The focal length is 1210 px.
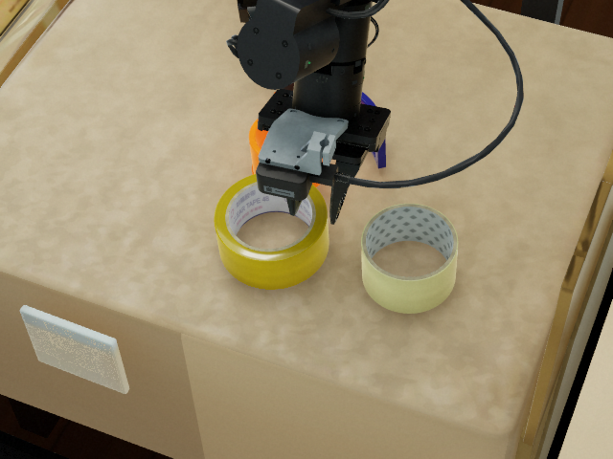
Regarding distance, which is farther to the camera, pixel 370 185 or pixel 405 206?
pixel 405 206

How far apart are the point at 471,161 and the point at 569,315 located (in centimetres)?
14.7

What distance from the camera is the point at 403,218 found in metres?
1.096

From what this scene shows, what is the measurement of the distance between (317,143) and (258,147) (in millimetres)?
214

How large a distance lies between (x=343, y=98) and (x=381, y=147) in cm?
17.2

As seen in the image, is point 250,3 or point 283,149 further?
point 250,3

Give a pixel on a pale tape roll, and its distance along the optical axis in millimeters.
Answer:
[436,287], 1052 millimeters

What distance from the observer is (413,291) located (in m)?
1.046

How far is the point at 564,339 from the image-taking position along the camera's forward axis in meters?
0.937

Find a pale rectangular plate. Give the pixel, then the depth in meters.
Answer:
[73,339], 1.096 meters

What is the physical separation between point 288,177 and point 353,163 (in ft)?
0.241

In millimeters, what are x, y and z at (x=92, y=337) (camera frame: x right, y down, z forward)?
(-191, 96, 1078)

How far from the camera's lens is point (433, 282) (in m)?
1.044

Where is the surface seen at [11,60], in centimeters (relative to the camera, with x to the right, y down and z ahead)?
(-35.9, -20.5, 146.5)

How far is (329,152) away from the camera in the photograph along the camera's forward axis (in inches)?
36.15

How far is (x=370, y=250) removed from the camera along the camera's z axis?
1099mm

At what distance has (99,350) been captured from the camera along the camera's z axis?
1.111 m

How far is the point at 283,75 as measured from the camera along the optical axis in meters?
0.903

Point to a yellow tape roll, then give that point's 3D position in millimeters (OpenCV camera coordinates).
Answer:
(278, 267), at (-25, 34, 1070)

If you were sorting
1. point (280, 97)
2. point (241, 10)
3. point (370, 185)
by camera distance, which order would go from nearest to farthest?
point (370, 185) → point (280, 97) → point (241, 10)
